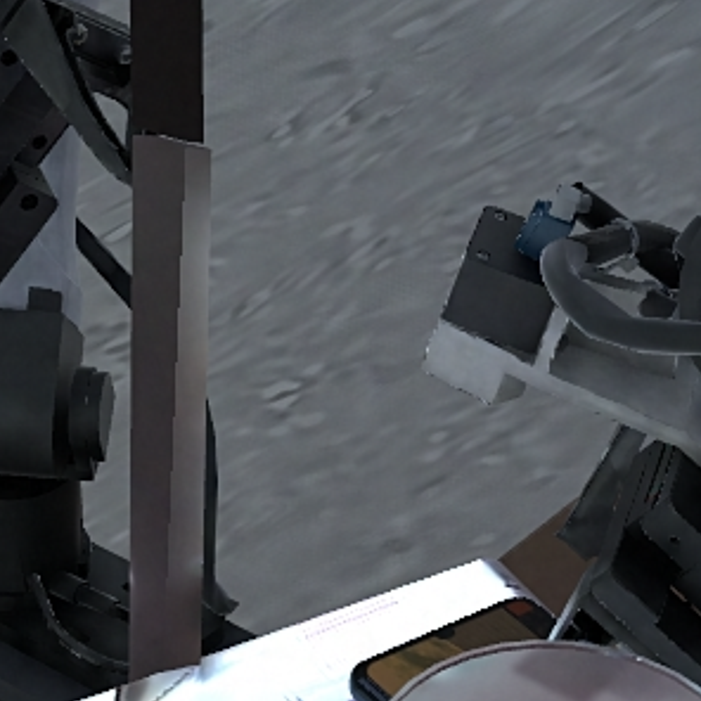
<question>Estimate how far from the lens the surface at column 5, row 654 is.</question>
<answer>180 centimetres</answer>
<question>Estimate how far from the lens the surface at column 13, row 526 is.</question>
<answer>178 centimetres</answer>
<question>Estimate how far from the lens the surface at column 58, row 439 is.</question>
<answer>174 centimetres</answer>
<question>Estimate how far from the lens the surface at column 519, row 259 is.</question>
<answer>117 centimetres</answer>
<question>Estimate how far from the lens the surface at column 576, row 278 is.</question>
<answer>110 centimetres</answer>
